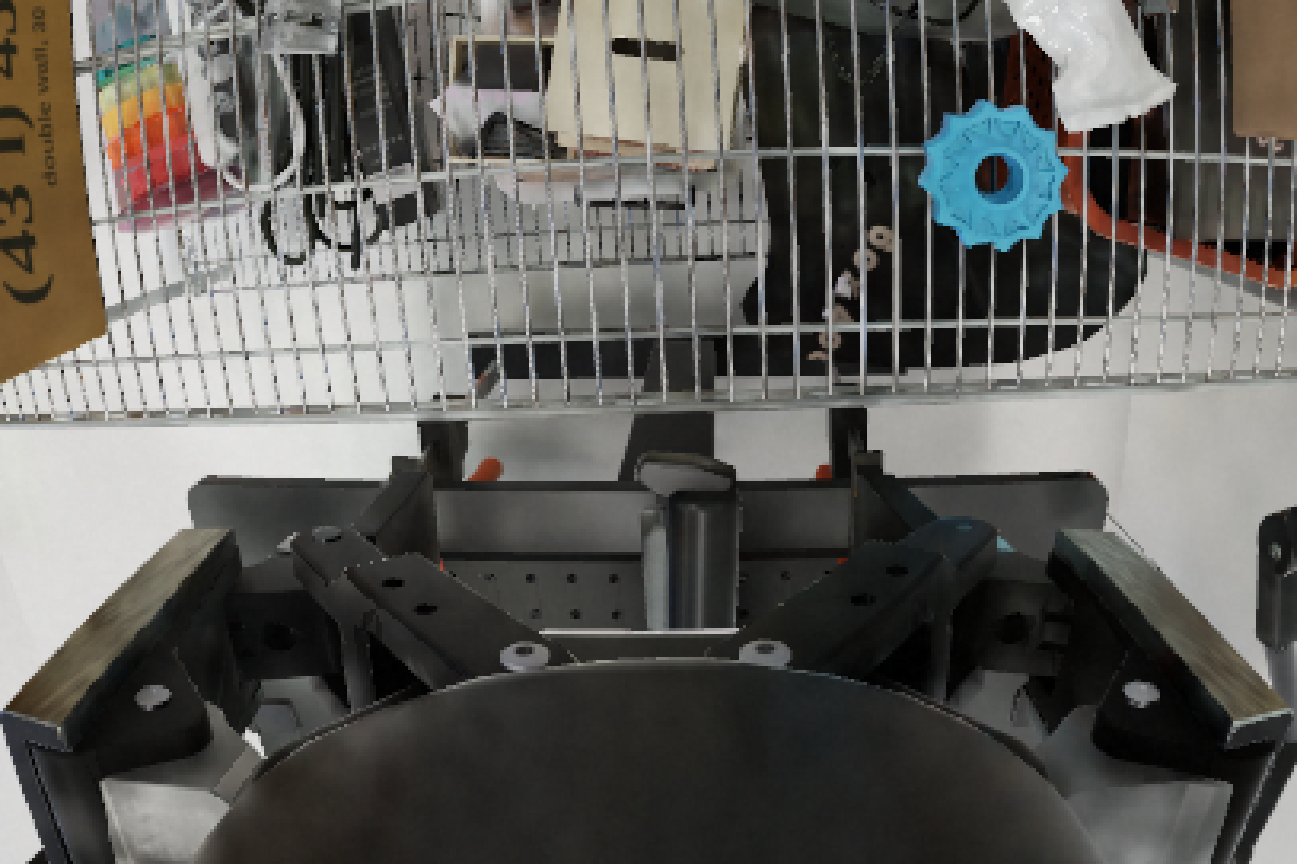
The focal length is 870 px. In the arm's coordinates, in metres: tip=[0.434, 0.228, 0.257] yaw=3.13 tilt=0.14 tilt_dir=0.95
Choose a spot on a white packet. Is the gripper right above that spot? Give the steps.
White packet: pixel (1091, 62)
Spot straight below the gripper: (693, 263)
Error right in the image ≈ 0.220 m
Error up in the image ≈ 0.128 m
Image right, in the arm's axes = (cos(yaw), sin(yaw)) = (cos(3.13), sin(3.13)) = (-1.000, 0.012)
Image up, in the arm's axes = (-sin(yaw), cos(yaw)) = (-0.012, -1.000)
Move = error right × image right + error up × image up = 0.220 × (-1.000, 0.012) + 0.128 × (-0.012, -1.000) = (-0.222, -0.125) m
Goal = tip + move = (0.434, 0.228) + (-0.222, -0.125) = (0.212, 0.103) m
Distance to move = √((-0.222)² + (-0.125)²) = 0.255 m
Lined up (within 0.02 m)? 0.255 ≥ 0.02, so no
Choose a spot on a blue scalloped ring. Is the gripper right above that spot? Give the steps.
Blue scalloped ring: pixel (1034, 148)
Spot straight below the gripper: (693, 263)
Error right in the image ≈ 0.186 m
Error up in the image ≈ 0.077 m
Image right, in the arm's axes = (cos(yaw), sin(yaw)) = (cos(3.13), sin(3.13)) = (-1.000, 0.012)
Image up, in the arm's axes = (-sin(yaw), cos(yaw)) = (-0.012, -1.000)
Move = error right × image right + error up × image up = 0.186 × (-1.000, 0.012) + 0.077 × (-0.012, -1.000) = (-0.187, -0.075) m
Goal = tip + move = (0.434, 0.228) + (-0.187, -0.075) = (0.247, 0.153) m
Distance to move = √((-0.187)² + (-0.075)²) = 0.201 m
Lined up (within 0.02 m)? 0.201 ≥ 0.02, so no
